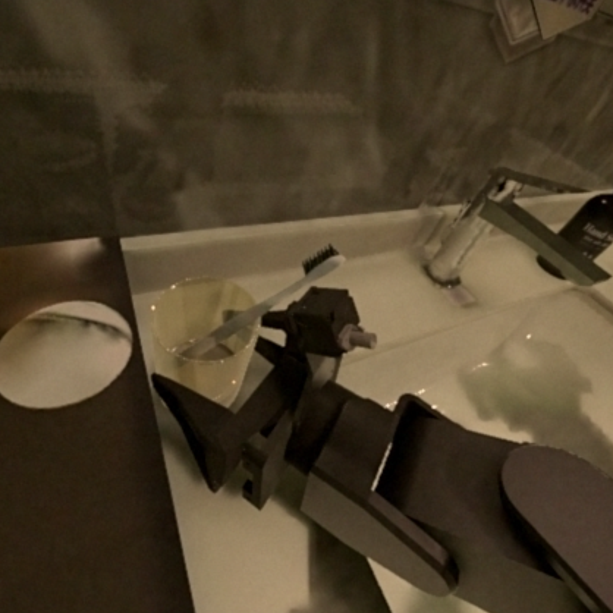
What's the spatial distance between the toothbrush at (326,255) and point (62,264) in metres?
0.186
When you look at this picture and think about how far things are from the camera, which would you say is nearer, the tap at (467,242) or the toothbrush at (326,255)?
toothbrush
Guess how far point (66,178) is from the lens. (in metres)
0.231
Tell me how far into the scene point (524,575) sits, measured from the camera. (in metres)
0.167
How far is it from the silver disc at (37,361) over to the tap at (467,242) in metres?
0.418
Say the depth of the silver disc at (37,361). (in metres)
0.195
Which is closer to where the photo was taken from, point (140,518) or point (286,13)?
point (140,518)
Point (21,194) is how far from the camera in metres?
0.227
